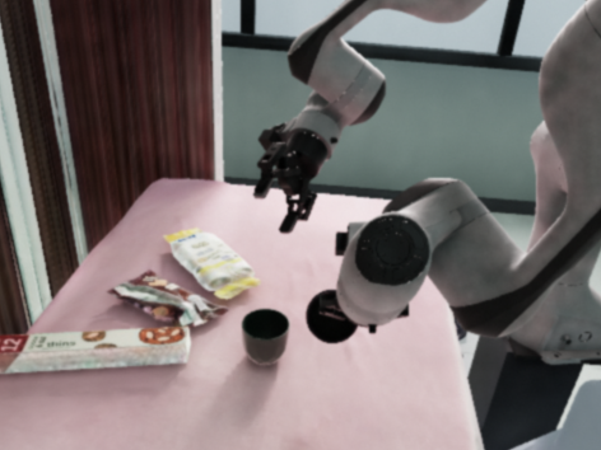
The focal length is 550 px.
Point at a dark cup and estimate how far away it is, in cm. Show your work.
Location: (265, 331)
Edge pixels: (266, 309), (266, 364)
Span in the image = 364 - 309 = 55 px
Real span ~ 9.2 cm
Depth = focal length * real span / span in the image = 550 * 9.2 / 55 = 92.0 cm
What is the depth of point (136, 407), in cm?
80.5
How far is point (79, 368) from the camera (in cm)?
85.8
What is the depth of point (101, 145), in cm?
138.1
